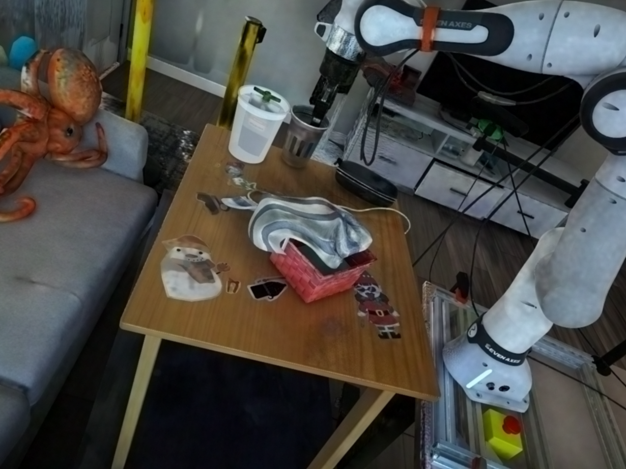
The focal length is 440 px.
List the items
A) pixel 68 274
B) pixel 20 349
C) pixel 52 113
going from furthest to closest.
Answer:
1. pixel 52 113
2. pixel 68 274
3. pixel 20 349

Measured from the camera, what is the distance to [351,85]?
9.400ft

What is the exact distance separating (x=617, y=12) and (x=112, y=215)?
1.389 metres

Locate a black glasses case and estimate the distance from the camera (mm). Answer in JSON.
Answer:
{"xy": [374, 184], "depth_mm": 1022}

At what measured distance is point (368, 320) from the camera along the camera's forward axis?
30.62 inches

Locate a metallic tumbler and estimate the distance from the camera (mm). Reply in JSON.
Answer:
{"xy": [299, 138], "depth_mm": 1005}

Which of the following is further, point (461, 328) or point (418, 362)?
point (461, 328)

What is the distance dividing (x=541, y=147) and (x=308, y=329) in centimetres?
63.1

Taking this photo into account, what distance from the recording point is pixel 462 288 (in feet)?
4.100

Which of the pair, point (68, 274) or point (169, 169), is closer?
point (68, 274)

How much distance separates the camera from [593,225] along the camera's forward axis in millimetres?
754

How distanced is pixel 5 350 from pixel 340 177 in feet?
2.869

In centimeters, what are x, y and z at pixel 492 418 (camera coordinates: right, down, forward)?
(38.5, 39.7, 95.5)

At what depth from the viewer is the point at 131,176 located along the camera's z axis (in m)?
1.652

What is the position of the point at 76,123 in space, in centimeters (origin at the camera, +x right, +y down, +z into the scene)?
(-79.2, -37.1, 148.4)

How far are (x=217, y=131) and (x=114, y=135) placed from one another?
678 millimetres

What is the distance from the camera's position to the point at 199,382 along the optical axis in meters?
1.154

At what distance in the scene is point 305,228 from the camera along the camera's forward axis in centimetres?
70.0

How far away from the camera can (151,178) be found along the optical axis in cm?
224.6
